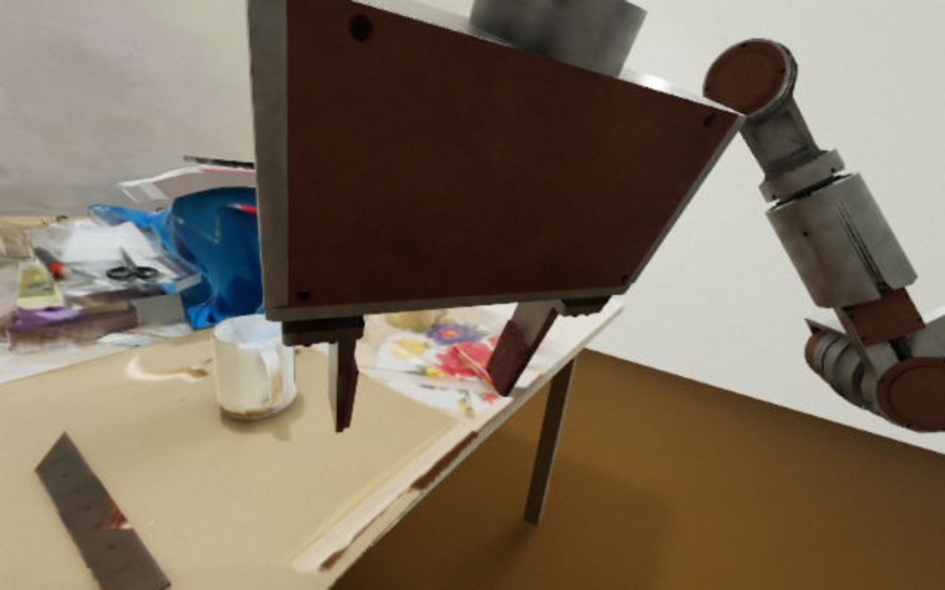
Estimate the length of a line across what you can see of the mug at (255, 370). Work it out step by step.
Actual size ≈ 12.0 cm
Edge pixels: (250, 315), (260, 417)
Size in pixels = √((260 − 250)² + (417 − 315)²) = 102 px
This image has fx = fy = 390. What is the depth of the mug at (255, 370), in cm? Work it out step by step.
Distance = focal length × actual size / size in pixels = 390 × 12.0 / 102 = 45.9 cm
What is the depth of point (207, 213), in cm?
60.2
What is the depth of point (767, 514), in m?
1.407
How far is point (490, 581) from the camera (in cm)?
106.5
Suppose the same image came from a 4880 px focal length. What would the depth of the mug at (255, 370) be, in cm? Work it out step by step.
Distance = focal length × actual size / size in pixels = 4880 × 12.0 / 102 = 574.1 cm
